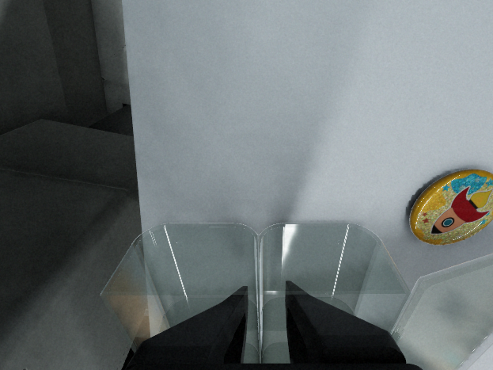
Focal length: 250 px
Please give the three-axis offset from the jaws to pixel <5, 89>. Reply in plain English.

Shift 294 millimetres left, 133 millimetres up and 189 millimetres forward.

Vertically, in the tool's frame, how far is it from the tool tip's line to pixel <7, 238>? Reply in plain English.

A correction of 27 millimetres up.

Measure the gap from the fingertips to pixel <56, 13>. Reply in plain English.

Estimated at 417 millimetres.

